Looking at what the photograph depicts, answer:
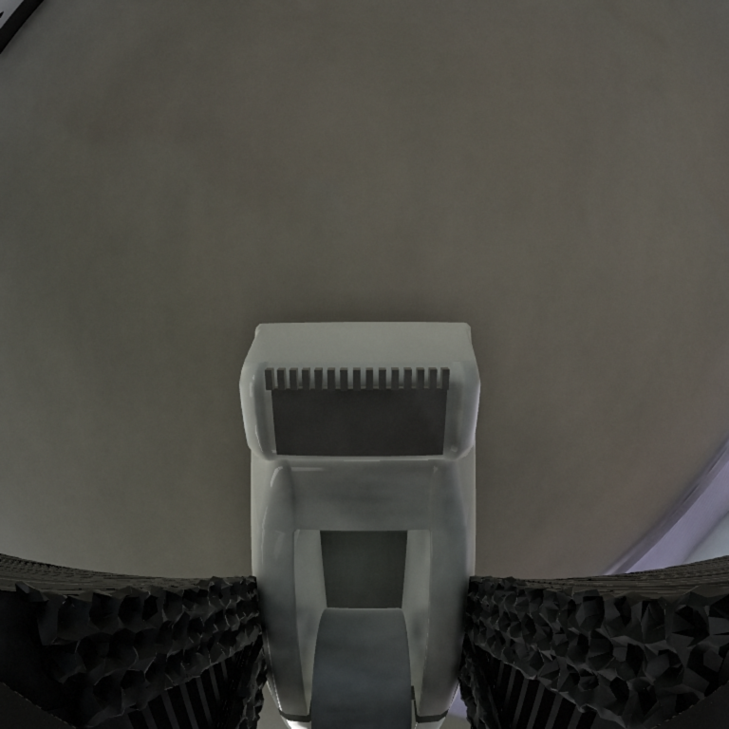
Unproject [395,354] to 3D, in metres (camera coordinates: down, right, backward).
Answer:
(-0.001, 0.004, -0.049)

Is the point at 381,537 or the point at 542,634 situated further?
the point at 381,537

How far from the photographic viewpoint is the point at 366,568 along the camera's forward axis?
9.0 centimetres

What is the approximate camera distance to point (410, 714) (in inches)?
1.78

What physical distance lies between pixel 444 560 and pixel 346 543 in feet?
0.13

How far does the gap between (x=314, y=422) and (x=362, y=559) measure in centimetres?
6.5

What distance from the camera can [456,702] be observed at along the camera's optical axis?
140 mm

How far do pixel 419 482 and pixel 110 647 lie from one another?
0.05 meters

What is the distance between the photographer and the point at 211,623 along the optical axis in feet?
0.13

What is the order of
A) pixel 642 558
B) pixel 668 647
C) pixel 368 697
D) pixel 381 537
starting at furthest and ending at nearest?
pixel 642 558
pixel 381 537
pixel 368 697
pixel 668 647

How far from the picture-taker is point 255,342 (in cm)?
6.0

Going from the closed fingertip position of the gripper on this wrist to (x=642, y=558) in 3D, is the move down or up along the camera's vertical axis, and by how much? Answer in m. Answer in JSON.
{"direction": "down", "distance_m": 0.031}

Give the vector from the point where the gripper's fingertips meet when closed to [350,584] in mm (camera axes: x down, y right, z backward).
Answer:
(4, -4, -15)

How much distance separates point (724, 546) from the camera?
0.348ft

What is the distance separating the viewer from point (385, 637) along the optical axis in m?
0.06

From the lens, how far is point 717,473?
11.2 cm

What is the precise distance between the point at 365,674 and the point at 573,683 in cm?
4.2

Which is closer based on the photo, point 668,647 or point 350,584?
point 668,647

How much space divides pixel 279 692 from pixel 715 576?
3.01 inches

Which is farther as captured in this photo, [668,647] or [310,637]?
[310,637]

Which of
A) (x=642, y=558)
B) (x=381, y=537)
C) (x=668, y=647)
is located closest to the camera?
(x=668, y=647)

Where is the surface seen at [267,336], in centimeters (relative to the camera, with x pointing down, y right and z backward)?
(-0.5, -1.8, -6.6)

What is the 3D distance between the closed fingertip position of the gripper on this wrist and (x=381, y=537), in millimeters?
18

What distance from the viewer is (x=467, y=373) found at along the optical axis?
0.04m

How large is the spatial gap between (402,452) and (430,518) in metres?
0.02

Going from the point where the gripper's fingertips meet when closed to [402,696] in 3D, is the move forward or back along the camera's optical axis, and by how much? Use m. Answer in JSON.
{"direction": "back", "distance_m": 0.029}

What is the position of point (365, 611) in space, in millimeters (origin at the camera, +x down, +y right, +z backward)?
(55, 0, -70)
